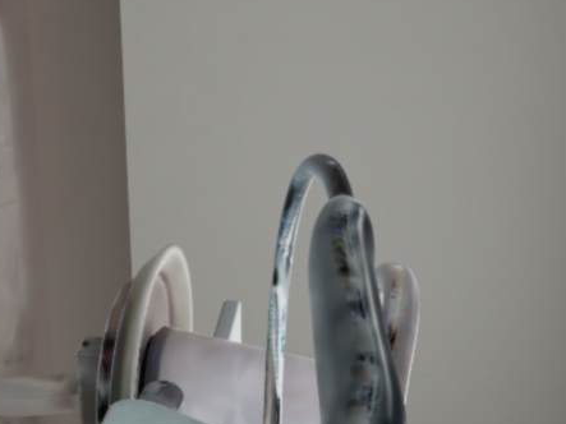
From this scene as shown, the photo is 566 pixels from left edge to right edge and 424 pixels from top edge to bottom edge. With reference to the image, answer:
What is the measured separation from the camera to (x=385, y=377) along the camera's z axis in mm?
174

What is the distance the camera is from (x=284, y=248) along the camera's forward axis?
342mm

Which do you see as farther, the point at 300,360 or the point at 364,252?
the point at 300,360

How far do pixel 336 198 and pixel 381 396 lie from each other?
0.073 meters

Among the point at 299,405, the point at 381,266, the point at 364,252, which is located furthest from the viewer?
the point at 299,405

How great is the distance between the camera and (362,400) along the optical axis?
167 millimetres

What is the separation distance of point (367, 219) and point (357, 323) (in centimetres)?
4.9

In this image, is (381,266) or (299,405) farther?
(299,405)

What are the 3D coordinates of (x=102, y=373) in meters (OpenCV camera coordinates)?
(-0.083, 0.075, 0.502)

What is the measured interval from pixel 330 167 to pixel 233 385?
0.264 m

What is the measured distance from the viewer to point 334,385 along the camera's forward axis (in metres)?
0.177

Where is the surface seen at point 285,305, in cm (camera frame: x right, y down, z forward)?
(0.1, 3.1, 35.3)

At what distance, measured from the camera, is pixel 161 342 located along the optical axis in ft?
1.715

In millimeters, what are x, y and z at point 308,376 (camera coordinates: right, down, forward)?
(12, 79, 519)

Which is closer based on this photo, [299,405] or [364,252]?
[364,252]

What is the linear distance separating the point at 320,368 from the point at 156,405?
169mm

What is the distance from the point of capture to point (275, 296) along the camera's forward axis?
351mm

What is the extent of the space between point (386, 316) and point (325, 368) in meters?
0.059

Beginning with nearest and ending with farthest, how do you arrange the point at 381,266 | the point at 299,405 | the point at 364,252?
the point at 364,252 → the point at 381,266 → the point at 299,405

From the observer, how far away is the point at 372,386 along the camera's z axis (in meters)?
0.171

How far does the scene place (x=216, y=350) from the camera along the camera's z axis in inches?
20.61

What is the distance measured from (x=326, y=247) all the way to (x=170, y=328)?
329 millimetres

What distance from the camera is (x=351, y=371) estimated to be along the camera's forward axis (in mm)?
175
